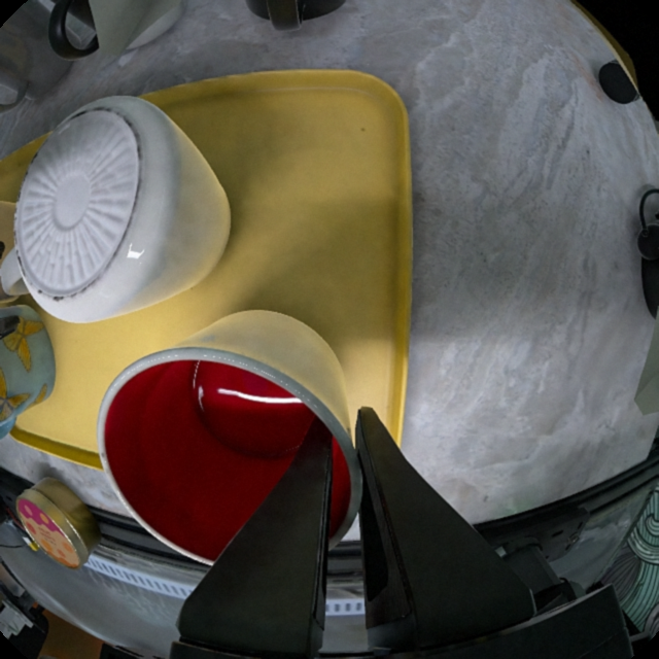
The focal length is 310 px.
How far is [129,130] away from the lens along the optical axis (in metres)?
0.072

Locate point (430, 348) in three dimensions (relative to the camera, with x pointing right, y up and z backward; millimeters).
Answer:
(61, -12, -180)

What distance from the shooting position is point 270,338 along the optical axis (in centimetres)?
9.6

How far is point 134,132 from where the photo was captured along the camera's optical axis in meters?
0.072

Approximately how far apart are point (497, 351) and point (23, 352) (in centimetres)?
32.9

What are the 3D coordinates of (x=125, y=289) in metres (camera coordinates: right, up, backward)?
(-0.068, 0.013, -0.086)

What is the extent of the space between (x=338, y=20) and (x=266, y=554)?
0.902ft

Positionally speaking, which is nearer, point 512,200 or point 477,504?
point 512,200

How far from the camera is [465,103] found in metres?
0.152

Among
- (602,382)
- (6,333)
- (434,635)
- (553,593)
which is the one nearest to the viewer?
(434,635)

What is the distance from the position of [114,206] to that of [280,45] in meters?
0.169

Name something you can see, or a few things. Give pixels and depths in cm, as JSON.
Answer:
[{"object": "round tin", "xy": [68, 496], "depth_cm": 19.0}, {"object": "white mug", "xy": [87, 186], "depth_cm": 7.8}]

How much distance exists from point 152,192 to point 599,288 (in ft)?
0.931

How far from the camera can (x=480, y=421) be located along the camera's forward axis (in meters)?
0.189

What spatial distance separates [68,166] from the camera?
75 mm

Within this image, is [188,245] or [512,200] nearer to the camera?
[188,245]

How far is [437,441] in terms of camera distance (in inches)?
7.51

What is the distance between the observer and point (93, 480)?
7.76 inches
